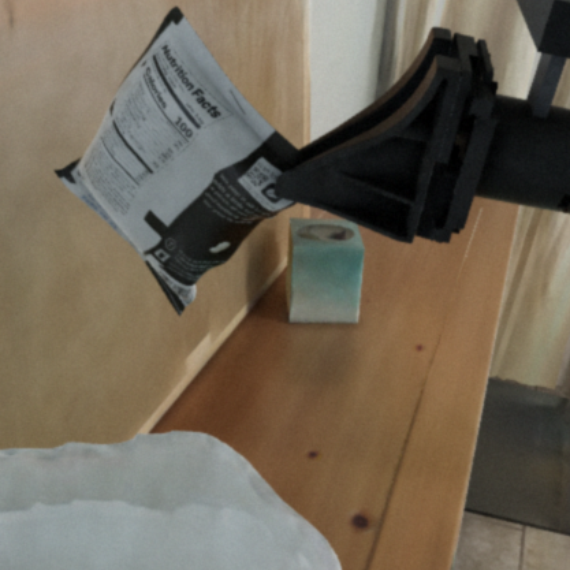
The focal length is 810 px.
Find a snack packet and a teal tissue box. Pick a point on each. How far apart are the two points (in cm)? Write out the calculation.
Snack packet: at (170, 205), depth ~ 47.1 cm
Teal tissue box: at (317, 278), depth ~ 124.6 cm
Offset in the image plane ~ 12.2 cm
Depth offset = 124.6 - 47.1 = 77.5 cm
Distance = sqrt(offset in the image plane**2 + depth offset**2) = sqrt(12.2**2 + 77.5**2) = 78.5 cm
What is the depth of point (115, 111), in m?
0.463
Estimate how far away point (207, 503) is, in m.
0.484
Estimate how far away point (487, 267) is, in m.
1.539
